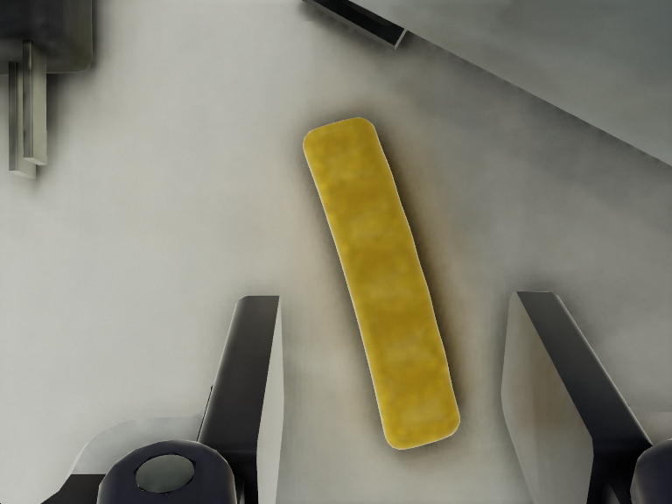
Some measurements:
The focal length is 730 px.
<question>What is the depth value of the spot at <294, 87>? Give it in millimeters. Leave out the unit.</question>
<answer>128</answer>
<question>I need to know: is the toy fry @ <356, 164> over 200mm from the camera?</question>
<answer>No.</answer>
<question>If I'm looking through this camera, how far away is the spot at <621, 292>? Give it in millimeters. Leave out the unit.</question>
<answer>125</answer>
